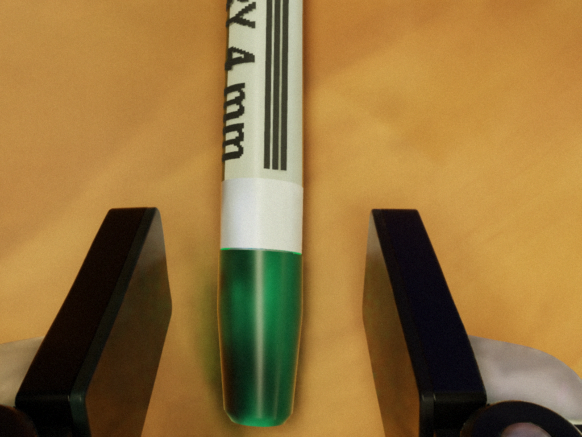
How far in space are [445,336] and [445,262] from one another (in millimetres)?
79

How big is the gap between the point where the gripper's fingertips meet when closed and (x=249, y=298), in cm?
2.4

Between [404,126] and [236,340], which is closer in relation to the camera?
[236,340]

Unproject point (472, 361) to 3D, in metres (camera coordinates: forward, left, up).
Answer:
(0.063, -0.019, -0.015)

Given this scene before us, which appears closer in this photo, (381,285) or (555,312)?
(381,285)

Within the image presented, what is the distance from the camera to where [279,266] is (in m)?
0.118

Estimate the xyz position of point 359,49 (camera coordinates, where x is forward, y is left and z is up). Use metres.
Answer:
(0.145, -0.017, 0.041)

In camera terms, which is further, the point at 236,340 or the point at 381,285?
the point at 236,340

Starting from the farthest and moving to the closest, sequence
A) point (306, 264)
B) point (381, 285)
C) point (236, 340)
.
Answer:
point (306, 264), point (236, 340), point (381, 285)

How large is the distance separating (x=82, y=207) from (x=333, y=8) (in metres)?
0.076

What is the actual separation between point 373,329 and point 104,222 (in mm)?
42

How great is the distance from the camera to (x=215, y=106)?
5.44 inches

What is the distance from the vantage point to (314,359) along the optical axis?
134mm

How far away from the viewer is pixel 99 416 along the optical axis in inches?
2.48

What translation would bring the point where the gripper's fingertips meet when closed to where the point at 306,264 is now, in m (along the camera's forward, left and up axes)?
(0.042, -0.007, -0.004)

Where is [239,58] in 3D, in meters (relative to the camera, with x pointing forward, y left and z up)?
(0.123, 0.011, 0.033)

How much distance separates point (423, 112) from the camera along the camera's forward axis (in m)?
0.145

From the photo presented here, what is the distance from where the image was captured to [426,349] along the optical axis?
0.064 m

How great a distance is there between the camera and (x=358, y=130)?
0.467 feet

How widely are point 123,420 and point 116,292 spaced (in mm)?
15

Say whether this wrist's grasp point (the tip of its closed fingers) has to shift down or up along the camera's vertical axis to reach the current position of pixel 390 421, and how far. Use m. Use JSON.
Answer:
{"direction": "down", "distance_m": 0.020}

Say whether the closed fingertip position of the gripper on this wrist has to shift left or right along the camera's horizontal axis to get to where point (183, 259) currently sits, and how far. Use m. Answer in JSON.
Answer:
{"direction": "left", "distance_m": 0.020}

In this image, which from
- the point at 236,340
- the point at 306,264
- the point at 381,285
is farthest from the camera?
the point at 306,264

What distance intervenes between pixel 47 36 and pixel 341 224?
3.12 inches

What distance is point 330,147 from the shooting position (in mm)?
141

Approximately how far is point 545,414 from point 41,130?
117mm

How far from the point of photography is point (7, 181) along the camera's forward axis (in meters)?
0.130
